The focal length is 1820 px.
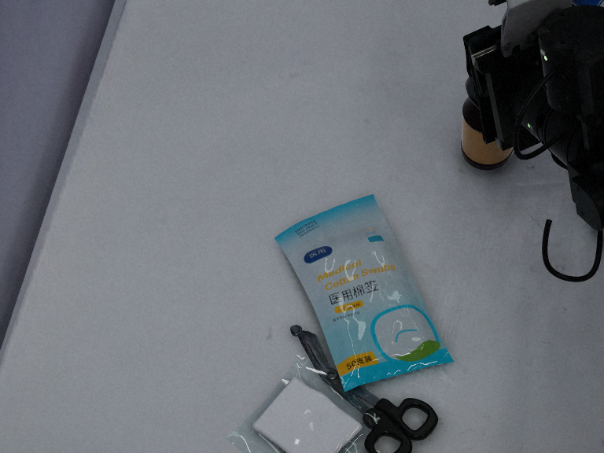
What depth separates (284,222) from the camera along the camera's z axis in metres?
1.54

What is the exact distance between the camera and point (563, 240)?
4.977 feet

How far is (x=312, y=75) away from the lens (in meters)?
1.61

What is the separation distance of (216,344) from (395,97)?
0.28 metres

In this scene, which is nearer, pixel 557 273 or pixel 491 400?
pixel 557 273

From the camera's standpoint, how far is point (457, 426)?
56.47 inches

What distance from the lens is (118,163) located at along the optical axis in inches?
61.93

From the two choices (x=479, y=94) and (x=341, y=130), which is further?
(x=341, y=130)

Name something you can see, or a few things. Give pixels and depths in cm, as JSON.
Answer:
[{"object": "black handled scissors", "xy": [394, 418], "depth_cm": 143.2}]

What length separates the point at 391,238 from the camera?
1.52 meters

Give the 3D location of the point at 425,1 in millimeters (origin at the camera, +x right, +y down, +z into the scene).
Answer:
(111, -204, 1650)

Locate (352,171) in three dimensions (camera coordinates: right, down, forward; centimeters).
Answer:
(4.3, -4.7, 156.0)

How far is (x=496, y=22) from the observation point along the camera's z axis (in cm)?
163.5

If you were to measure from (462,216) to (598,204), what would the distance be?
0.30 meters

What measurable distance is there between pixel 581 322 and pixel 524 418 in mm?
99

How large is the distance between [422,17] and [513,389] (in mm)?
376

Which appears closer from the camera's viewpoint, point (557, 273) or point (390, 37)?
point (557, 273)

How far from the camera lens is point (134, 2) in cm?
166.2
